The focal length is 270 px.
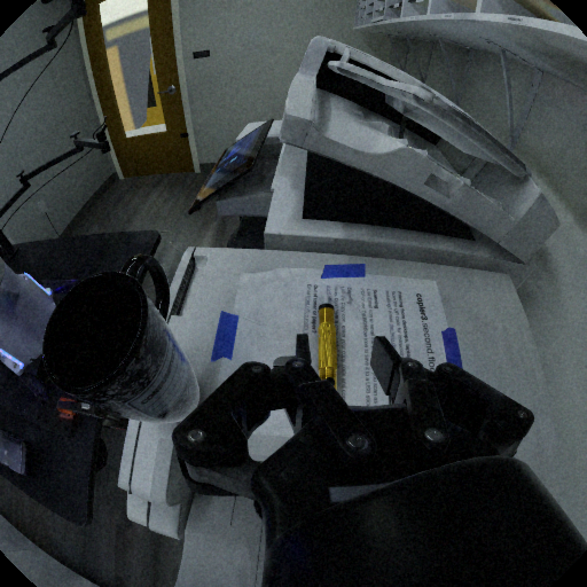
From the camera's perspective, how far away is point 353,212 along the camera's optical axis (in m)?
0.417

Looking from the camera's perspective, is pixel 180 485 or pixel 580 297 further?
pixel 580 297

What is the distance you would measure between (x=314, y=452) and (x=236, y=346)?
0.773ft

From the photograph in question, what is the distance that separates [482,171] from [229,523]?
684 mm

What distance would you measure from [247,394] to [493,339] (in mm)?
363

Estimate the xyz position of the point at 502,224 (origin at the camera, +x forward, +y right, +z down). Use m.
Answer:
(0.317, 0.322, -0.107)

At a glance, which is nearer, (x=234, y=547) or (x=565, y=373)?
(x=234, y=547)

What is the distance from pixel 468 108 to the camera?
0.659 meters

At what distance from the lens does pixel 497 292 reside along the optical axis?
1.148 feet

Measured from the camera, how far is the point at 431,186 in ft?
0.974

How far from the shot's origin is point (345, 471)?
64mm

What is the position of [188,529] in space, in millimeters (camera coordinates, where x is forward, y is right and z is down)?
(209, -122, 273)

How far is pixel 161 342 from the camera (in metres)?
0.152

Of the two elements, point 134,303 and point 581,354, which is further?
point 581,354

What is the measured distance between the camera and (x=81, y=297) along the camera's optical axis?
154mm

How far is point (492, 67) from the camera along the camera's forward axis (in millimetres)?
461

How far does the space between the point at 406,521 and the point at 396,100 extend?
56.7cm
